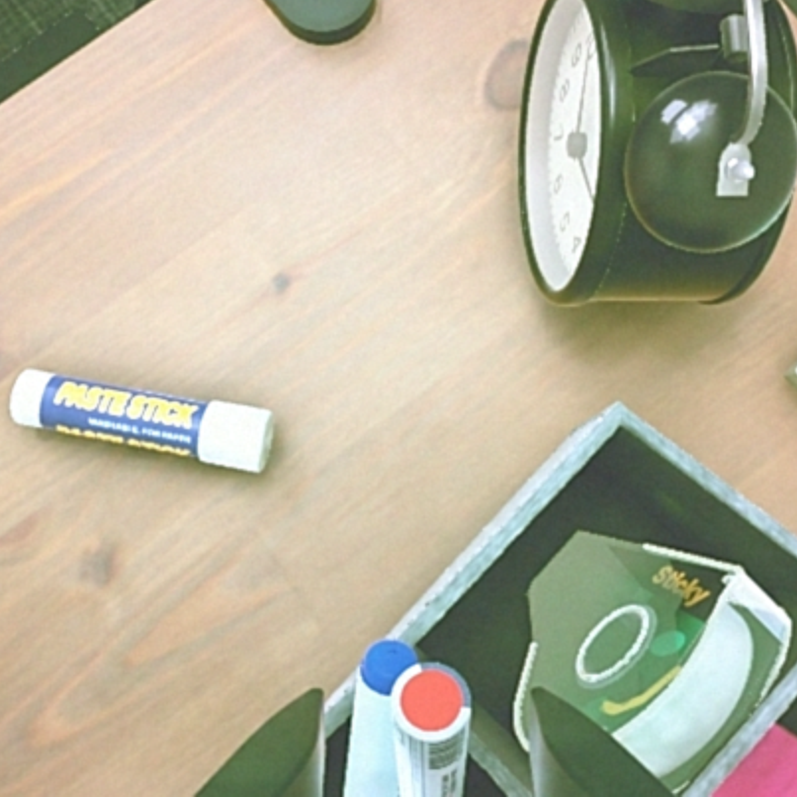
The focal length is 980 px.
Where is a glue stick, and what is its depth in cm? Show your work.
Pixel: (167, 424)
Edges: (14, 394), (201, 429)
Apparent size = √((201 − 14)² + (429 − 394)²) = 190 px
Real size ≈ 6.3 cm
Depth = focal length × real size / apparent size = 980 × 6.3 / 190 = 32.5 cm
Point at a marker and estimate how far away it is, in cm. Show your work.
Pixel: (422, 760)
Edges: (394, 729), (468, 729)
Apparent size = 468 − 394 = 74 px
Real size ≈ 1.6 cm
Depth = focal length × real size / apparent size = 980 × 1.6 / 74 = 21.2 cm
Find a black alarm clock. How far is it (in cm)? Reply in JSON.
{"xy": [671, 196], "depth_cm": 23.5}
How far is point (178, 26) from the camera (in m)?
0.361
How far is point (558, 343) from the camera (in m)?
0.340
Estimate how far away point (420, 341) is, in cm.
34.1
